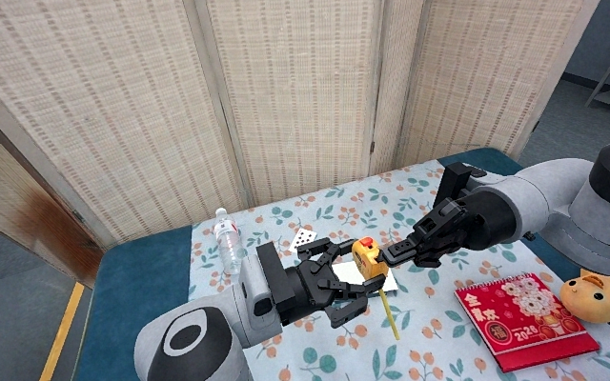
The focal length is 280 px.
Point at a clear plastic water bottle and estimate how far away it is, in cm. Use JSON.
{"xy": [224, 234], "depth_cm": 76.3}
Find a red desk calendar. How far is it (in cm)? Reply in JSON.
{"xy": [512, 306], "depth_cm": 62.2}
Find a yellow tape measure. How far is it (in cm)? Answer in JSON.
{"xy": [365, 251], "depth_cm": 41.9}
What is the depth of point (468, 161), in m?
1.038
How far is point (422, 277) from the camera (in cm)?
70.4
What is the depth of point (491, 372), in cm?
54.5
